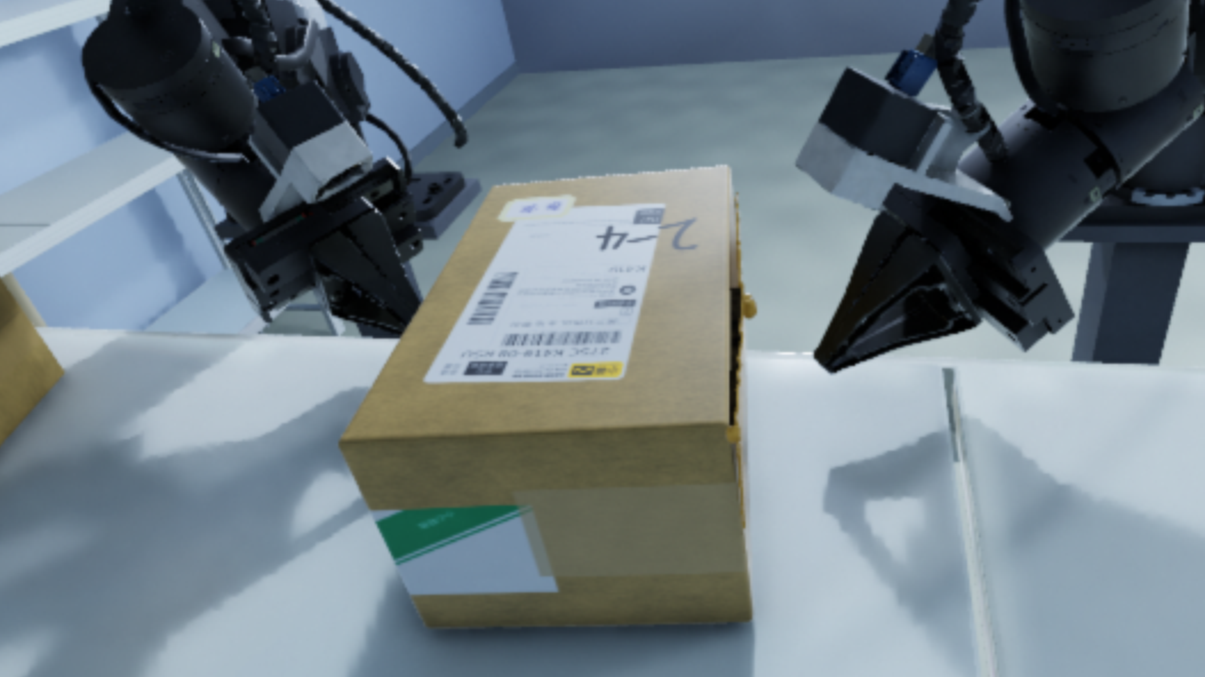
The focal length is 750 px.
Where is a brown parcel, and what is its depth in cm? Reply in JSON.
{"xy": [543, 433], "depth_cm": 24.5}
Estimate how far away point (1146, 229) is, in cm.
47.4
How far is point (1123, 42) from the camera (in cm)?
27.4
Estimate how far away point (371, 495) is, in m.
0.26
